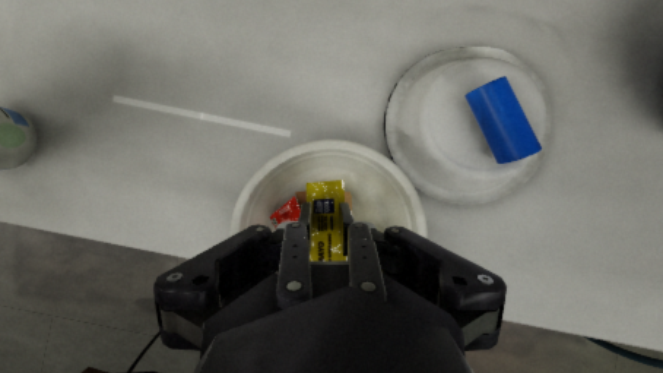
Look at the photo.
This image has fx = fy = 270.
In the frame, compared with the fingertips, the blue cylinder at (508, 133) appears higher.
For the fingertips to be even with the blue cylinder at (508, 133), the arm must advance 14 mm.
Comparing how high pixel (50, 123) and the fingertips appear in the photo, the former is higher.
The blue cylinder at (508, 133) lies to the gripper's right.
